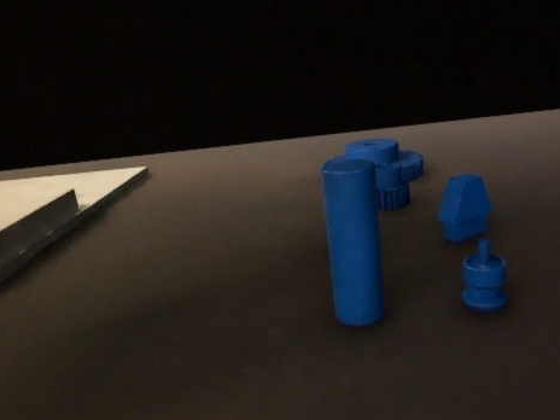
> Need depth of the blue upright block seen at (465,219) from the camera.
(a) 20.4 cm
(b) 76.7 cm
(c) 39.6 cm
(a) 20.4 cm
> Estimate the true distance between the blue upright block seen at (465,219) and the blue cylinder seen at (343,210).
(a) 13.7 cm
(b) 8.1 cm
(b) 8.1 cm
> How far does the blue cylinder seen at (343,210) lie from the point of view of this shot?
(a) 14.6 cm
(b) 22.7 cm
(a) 14.6 cm
> What depth does the camera see the white task board seen at (41,211) at?
(a) 15.3 cm
(b) 27.2 cm
(b) 27.2 cm
> Estimate the true distance between the point at (246,383) and the white task board seen at (41,211).
(a) 18.0 cm
(b) 11.2 cm
(a) 18.0 cm
